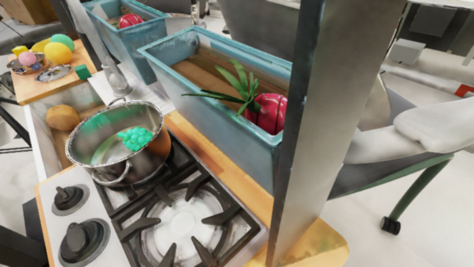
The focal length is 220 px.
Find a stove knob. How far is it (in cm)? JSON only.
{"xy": [78, 238], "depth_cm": 25.9}
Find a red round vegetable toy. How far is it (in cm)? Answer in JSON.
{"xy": [269, 112], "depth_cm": 20.2}
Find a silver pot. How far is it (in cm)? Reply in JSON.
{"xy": [99, 148], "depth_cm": 34.3}
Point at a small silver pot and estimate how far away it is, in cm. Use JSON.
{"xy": [42, 60], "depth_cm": 66.5}
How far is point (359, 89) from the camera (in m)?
0.129
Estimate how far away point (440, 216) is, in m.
0.825
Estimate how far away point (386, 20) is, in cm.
10.3
